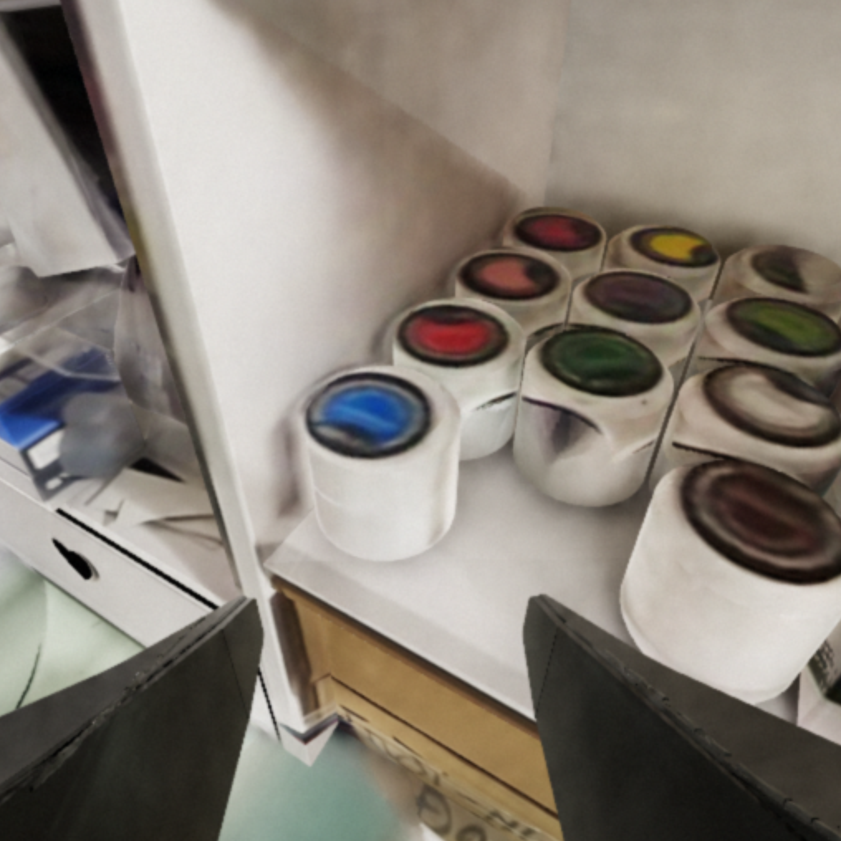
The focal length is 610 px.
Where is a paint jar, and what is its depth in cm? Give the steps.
Pixel: (376, 414)
Edge pixels: (382, 365), (382, 560)
Size in the image = 560 − 365 = 195 px
True size ≈ 4.7 cm
Depth = focal length × true size / size in the image = 610 × 4.7 / 195 = 14.7 cm
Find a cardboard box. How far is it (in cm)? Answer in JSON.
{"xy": [519, 823], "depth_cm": 19.5}
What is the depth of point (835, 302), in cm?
18.2
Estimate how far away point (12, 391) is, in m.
0.188
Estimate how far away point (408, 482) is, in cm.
13.0
